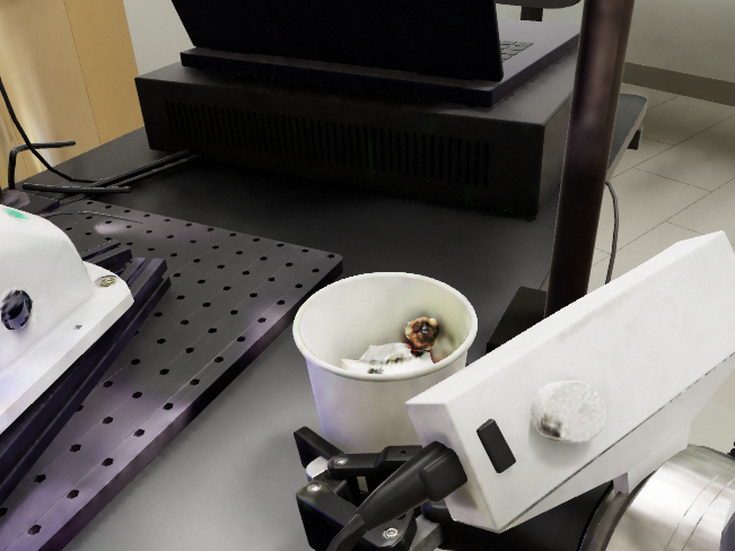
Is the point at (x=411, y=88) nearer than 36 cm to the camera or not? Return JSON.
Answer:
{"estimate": false}
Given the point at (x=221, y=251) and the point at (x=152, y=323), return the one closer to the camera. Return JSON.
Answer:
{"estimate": "point at (x=152, y=323)"}
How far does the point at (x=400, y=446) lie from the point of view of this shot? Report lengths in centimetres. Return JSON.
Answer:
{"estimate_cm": 30.2}
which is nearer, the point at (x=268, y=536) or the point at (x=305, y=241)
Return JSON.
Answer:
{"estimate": "point at (x=268, y=536)"}
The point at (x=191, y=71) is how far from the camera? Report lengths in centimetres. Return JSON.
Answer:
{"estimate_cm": 80.8}
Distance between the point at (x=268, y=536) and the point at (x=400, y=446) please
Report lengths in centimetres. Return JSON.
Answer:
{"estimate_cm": 10.5}
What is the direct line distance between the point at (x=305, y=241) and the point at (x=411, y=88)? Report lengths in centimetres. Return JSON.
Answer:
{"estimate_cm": 18.0}
